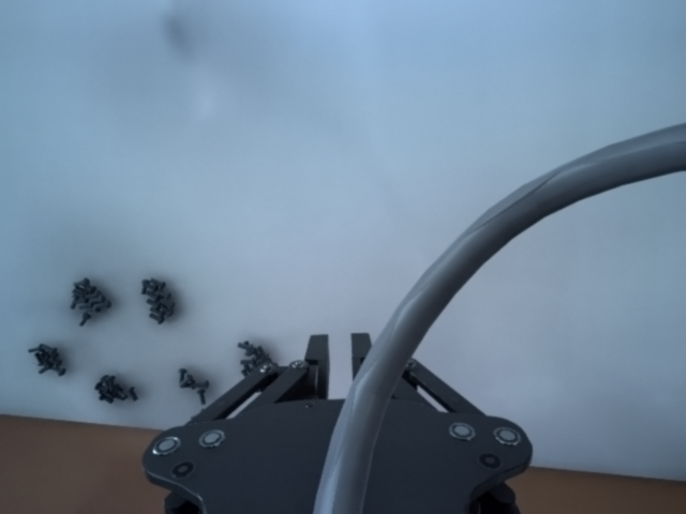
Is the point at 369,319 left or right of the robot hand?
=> right
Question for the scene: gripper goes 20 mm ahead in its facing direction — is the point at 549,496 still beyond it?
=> yes
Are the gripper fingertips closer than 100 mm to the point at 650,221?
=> no
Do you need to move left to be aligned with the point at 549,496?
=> no
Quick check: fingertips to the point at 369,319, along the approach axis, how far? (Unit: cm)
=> ~6.9 cm
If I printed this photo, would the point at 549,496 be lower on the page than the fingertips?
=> yes
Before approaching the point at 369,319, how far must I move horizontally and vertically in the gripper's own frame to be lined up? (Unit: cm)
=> 1.6 cm to the right, 1.9 cm down
